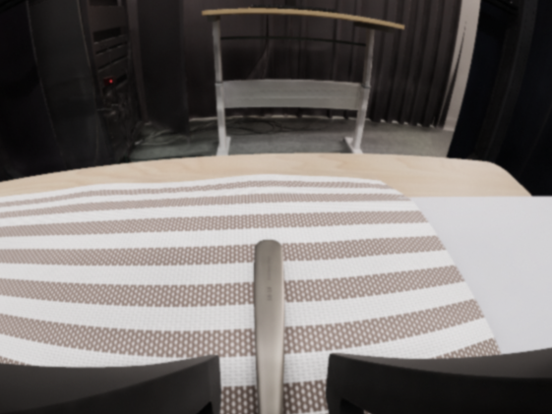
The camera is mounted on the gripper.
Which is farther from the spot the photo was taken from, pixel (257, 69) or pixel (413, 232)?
pixel (257, 69)
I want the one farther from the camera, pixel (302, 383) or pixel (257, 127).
pixel (257, 127)
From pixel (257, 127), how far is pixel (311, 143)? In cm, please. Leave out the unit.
39.7
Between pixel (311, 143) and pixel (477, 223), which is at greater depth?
pixel (311, 143)
